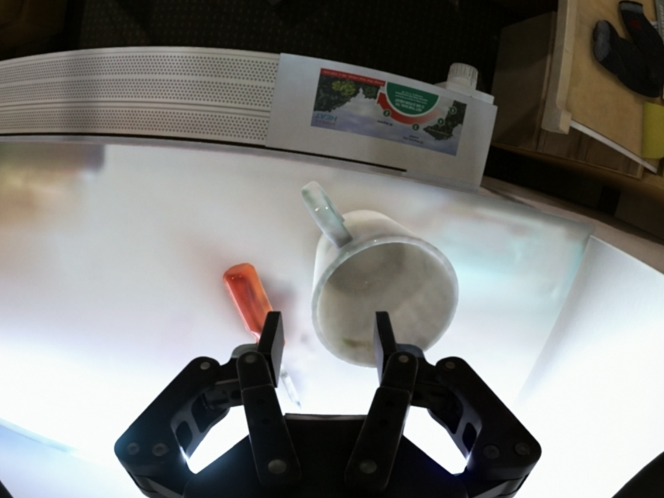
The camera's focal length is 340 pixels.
Operator: which is deeper the spot at pixel x=529, y=61 or the yellow paper note at x=661, y=114
Robot: spot at pixel x=529, y=61
Operator: How far off is the spot at pixel x=467, y=127 from whoever took this picture? Give it in centimetres.
Robot: 42.4
Operator: distance camera the screwdriver at x=248, y=282
Give it in centimetres.
Robot: 27.5
Operator: Which is closest to the camera between the spot at pixel x=188, y=13 and the spot at pixel x=153, y=76?
Robot: spot at pixel x=153, y=76
Operator: Camera-to-white mug at x=377, y=255 range? Give it in centimetres.
Robot: 30.1
Operator: Checking: how far is the yellow paper note at x=661, y=114 from the white mug at x=377, y=255? Give it in centimetres.
Robot: 49.6
